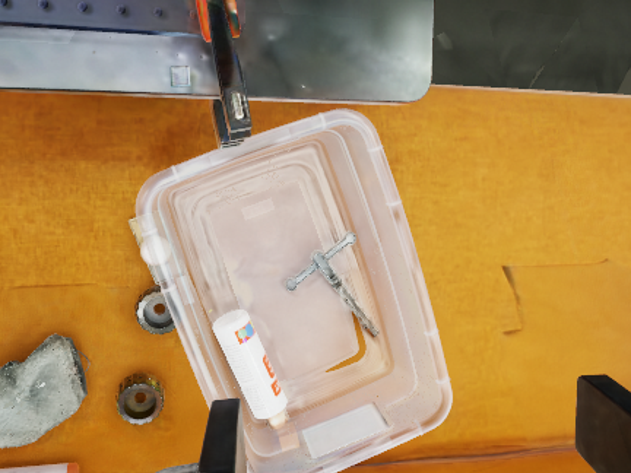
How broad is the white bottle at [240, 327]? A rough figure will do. 2in
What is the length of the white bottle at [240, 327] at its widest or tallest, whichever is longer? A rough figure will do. 6in
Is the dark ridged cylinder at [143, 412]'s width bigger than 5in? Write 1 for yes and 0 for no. 0
